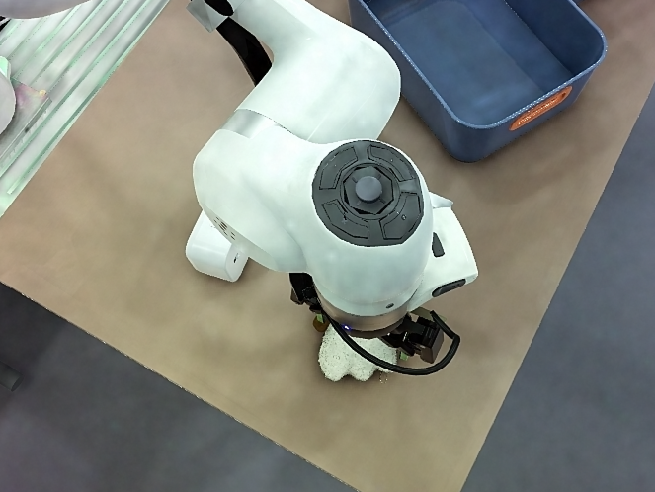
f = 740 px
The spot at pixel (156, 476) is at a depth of 161.1 cm.
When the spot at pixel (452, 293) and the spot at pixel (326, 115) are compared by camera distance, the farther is the spot at pixel (452, 293).
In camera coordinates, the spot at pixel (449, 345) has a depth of 78.9 cm.
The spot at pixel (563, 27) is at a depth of 85.7 cm.
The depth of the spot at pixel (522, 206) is 84.2 cm.
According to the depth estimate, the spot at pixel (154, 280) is 83.3 cm from the camera.
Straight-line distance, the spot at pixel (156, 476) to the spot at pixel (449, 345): 103.8 cm.
